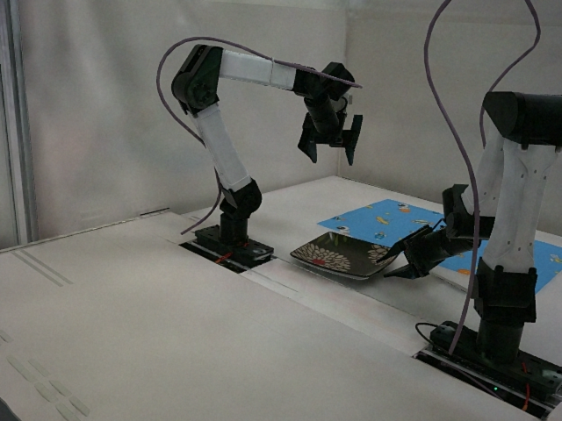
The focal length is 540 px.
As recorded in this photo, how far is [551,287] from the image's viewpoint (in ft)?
3.775

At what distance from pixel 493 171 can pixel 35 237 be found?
97.1 centimetres

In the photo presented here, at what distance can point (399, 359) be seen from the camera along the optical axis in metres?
0.856

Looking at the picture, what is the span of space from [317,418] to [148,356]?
0.278m

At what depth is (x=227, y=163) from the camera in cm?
113.9

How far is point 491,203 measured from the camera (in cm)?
89.9

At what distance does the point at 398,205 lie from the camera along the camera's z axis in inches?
64.47

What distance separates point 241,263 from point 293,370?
40.2 cm

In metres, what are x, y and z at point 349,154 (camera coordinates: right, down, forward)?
(0.164, -0.134, 1.294)

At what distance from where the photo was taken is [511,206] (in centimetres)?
77.7

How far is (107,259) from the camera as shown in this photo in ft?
3.764

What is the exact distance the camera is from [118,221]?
1366 mm

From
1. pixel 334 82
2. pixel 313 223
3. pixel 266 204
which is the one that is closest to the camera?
pixel 334 82

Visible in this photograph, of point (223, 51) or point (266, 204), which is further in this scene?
point (266, 204)

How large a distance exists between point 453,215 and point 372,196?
0.782 m

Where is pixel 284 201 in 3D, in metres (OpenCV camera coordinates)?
(0.009, -0.028, 1.615)

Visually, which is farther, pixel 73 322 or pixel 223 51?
pixel 223 51

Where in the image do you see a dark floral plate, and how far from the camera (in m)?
(338, 246), 1.269 m
